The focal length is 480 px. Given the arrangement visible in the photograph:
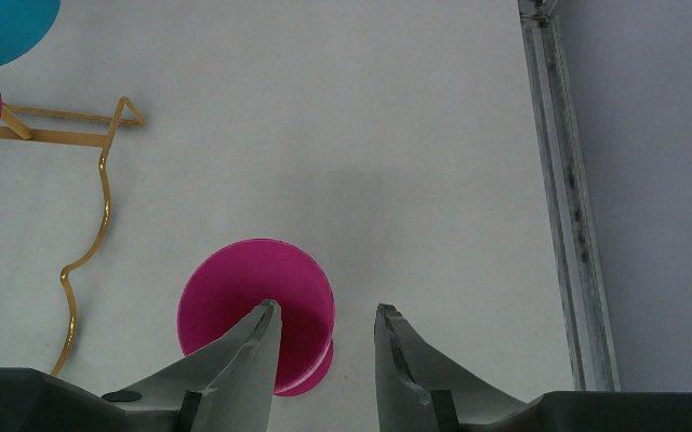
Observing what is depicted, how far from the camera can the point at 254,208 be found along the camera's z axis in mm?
457

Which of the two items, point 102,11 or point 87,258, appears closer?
point 87,258

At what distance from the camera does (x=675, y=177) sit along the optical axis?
1.255 ft

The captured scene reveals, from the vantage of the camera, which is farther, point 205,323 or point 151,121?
point 151,121

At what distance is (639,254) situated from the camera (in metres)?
0.426

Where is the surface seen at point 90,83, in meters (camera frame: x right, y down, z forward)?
(-0.270, -0.140, 0.509)

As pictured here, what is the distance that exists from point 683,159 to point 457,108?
20.5 cm

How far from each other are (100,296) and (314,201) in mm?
208

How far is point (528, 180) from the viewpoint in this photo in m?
0.470

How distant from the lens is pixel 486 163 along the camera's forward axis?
18.79 inches

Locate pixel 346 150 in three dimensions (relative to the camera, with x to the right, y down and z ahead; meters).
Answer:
(0.001, -0.065, 0.482)

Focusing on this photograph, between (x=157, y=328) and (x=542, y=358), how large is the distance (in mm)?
329

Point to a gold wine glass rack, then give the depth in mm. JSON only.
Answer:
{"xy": [18, 131], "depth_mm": 416}

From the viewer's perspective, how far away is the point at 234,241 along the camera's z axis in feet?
1.460

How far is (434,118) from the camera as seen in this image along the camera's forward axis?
49.6 centimetres

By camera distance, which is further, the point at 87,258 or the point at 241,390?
the point at 87,258

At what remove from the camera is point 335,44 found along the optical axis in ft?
1.742

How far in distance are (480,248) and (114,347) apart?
1.091ft
